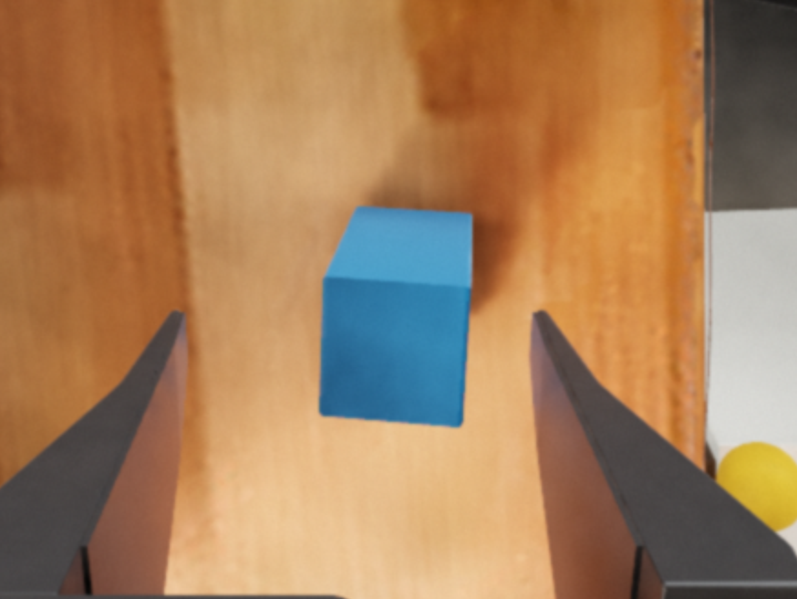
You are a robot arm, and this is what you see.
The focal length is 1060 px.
Is the blue toy at 405,265 more than 7 cm in width? True or false?
False.
